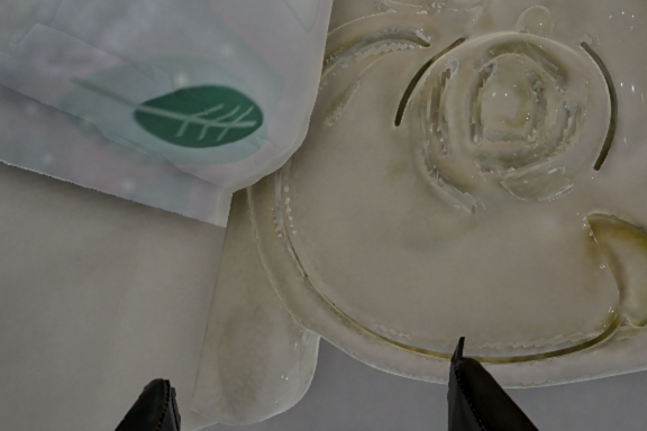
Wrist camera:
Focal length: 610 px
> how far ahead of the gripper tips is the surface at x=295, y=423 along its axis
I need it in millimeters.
That'd be 95 mm.
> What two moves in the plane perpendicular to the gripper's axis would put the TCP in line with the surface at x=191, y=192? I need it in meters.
Shift 0.035 m left and 0.018 m down.
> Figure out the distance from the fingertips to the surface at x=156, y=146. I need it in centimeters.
Roughly 8.1 cm.
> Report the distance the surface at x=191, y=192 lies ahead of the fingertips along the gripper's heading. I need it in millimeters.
Looks like 86 mm.
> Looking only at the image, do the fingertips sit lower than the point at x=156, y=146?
Yes.
